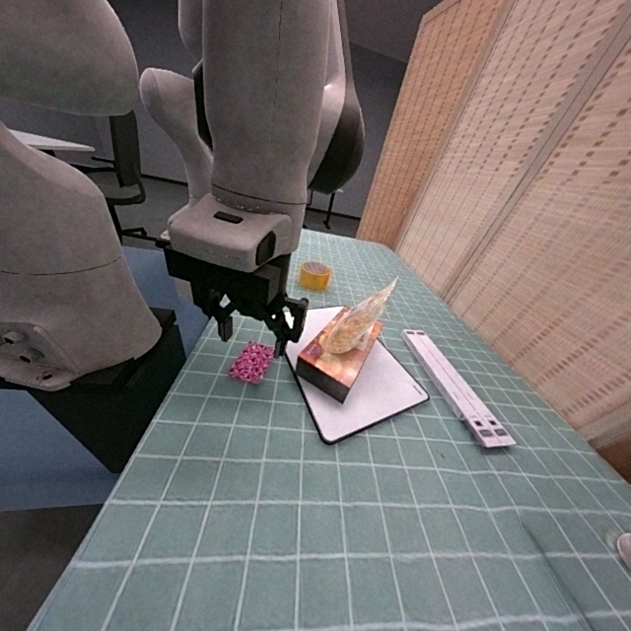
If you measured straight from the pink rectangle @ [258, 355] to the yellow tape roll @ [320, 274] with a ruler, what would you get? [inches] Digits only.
12.2

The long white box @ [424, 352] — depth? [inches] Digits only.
18.2

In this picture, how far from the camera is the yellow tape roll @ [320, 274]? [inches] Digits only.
23.5

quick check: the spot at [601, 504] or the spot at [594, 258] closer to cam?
spot at [601, 504]

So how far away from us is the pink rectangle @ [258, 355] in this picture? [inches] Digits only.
15.1

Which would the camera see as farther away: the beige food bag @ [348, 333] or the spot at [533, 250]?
spot at [533, 250]

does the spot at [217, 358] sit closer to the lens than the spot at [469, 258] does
yes

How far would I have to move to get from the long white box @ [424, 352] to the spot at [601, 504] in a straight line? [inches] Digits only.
11.7

